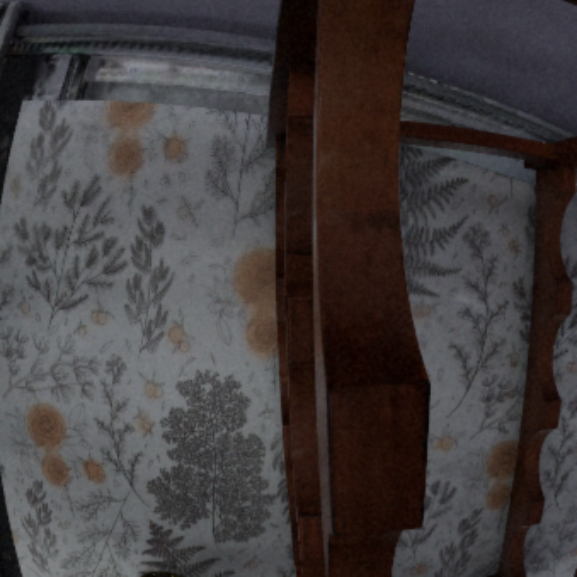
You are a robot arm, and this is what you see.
| closest between the brown wooden wine rack at <324, 128> and the spot at <24, 16> | The brown wooden wine rack at <324, 128>. |
| line length the brown wooden wine rack at <324, 128> to the spot at <17, 366> | 13.7 inches. |
| the spot at <135, 506> observed depth | 13.3 inches. |
